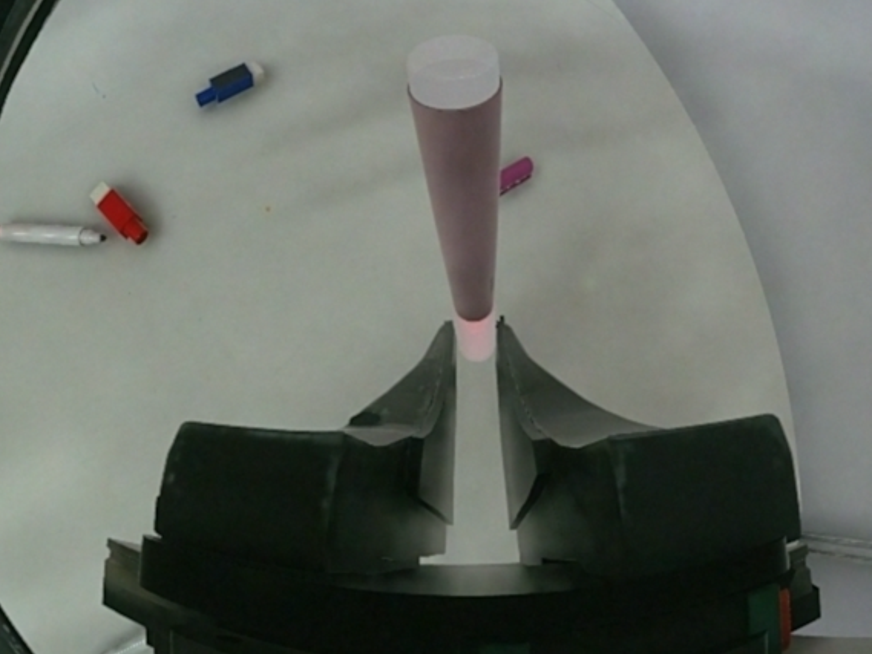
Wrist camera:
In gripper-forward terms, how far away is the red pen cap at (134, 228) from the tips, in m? Close to 0.034 m.
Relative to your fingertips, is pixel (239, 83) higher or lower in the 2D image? In the 2D image, pixel (239, 83) appears higher than the fingertips.
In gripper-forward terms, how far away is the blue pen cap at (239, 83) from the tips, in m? Close to 0.121 m.
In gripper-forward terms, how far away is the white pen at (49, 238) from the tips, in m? Close to 0.022 m.
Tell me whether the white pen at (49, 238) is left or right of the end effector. The answer is left.
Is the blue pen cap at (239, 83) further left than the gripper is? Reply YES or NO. YES.
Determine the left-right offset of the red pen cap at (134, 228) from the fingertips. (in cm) 15.8 cm left.
